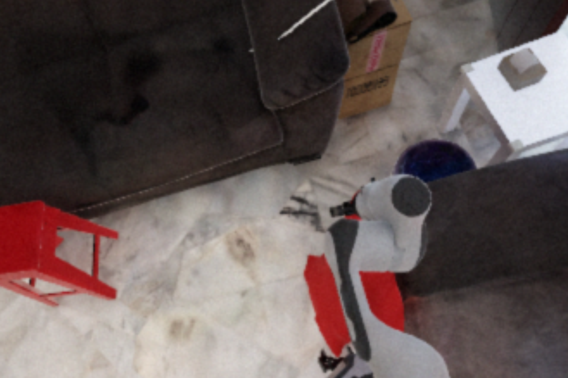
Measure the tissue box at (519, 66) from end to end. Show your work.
Physical span ≈ 12.2 cm
Edge pixels: (510, 53), (532, 84)
Span in the image = √((532 − 510)² + (84 − 53)²) = 38 px
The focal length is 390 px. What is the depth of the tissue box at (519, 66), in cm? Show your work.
Distance from the camera = focal length × physical span ÷ span in the image = 390 × 12.2 ÷ 38 = 125.2 cm
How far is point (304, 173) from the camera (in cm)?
167.9
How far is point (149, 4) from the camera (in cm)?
140.7
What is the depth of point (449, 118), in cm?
151.6
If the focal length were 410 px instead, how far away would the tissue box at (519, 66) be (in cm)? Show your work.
Distance from the camera = focal length × physical span ÷ span in the image = 410 × 12.2 ÷ 38 = 131.6 cm
